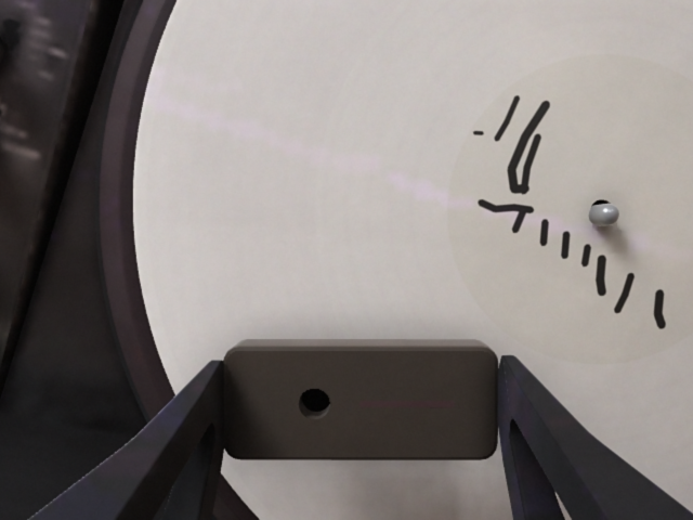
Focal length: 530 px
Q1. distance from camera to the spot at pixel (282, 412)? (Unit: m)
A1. I'd estimate 0.131 metres.

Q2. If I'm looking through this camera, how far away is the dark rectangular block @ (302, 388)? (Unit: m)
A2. 0.131 metres or so.

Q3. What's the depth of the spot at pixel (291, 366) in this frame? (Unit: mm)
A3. I'd estimate 131 millimetres.

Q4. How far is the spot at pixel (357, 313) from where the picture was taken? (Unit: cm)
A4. Roughly 16.9 centimetres from the viewpoint.

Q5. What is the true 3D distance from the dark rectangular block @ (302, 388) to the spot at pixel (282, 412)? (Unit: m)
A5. I'd say 0.008 metres.

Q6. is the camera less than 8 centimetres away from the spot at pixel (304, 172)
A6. no

